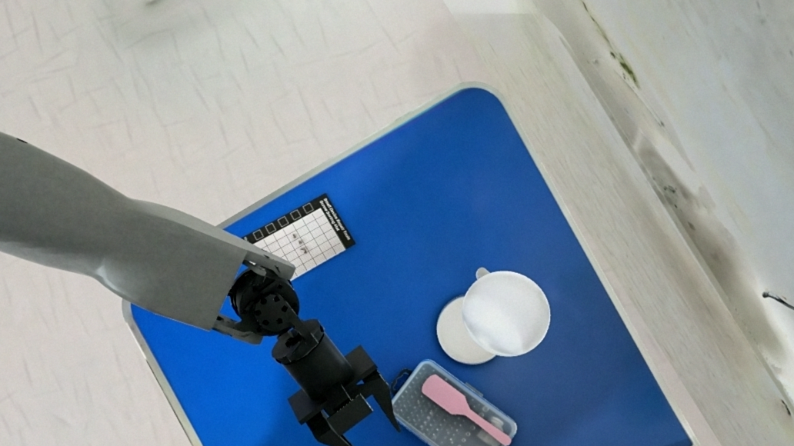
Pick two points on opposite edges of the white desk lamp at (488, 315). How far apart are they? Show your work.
Real size ≈ 9.8 cm
Edge pixels: (464, 294), (527, 351)
Apparent size = √((527 − 464)² + (351 − 294)²) = 85 px
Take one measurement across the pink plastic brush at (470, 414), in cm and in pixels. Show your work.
Real size ≈ 13.7 cm
Edge pixels: (425, 381), (509, 443)
Apparent size = √((509 − 425)² + (443 − 381)²) = 104 px
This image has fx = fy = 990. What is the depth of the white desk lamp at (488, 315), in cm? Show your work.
Depth = focal length × real size ÷ apparent size = 990 × 9.8 ÷ 85 = 114.1 cm
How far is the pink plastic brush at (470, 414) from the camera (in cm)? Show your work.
Depth = focal length × real size ÷ apparent size = 990 × 13.7 ÷ 104 = 130.4 cm
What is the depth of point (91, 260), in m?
0.931
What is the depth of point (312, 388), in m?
1.057
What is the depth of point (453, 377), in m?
1.311
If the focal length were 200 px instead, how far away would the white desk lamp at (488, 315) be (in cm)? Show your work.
Depth = focal length × real size ÷ apparent size = 200 × 9.8 ÷ 85 = 23.1 cm
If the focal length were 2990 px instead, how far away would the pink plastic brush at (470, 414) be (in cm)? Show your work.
Depth = focal length × real size ÷ apparent size = 2990 × 13.7 ÷ 104 = 393.9 cm
